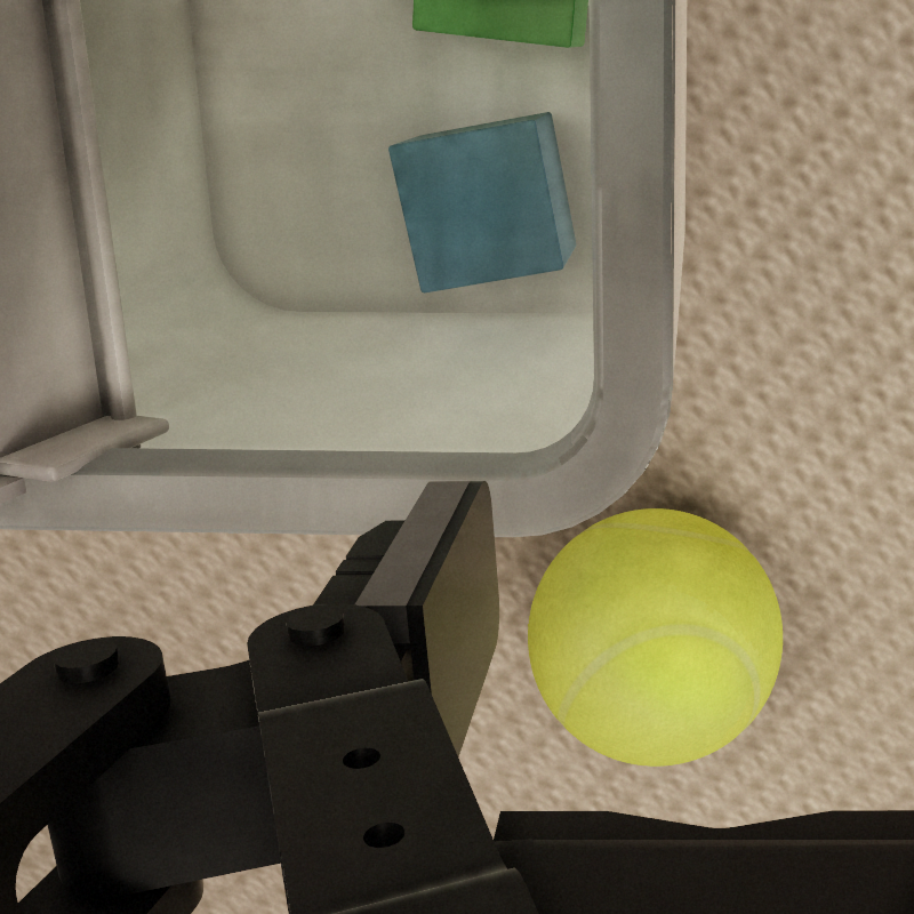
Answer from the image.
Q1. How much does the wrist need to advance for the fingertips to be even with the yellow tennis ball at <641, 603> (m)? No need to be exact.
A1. 0.13

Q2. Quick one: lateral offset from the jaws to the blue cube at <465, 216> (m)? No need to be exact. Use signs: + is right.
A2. -0.06

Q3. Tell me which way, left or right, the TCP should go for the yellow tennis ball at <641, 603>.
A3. left

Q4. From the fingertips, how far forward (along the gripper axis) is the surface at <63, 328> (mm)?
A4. 52

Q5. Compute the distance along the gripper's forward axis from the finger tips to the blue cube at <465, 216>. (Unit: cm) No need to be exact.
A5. 16

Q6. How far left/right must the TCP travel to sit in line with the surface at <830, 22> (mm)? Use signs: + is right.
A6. 30

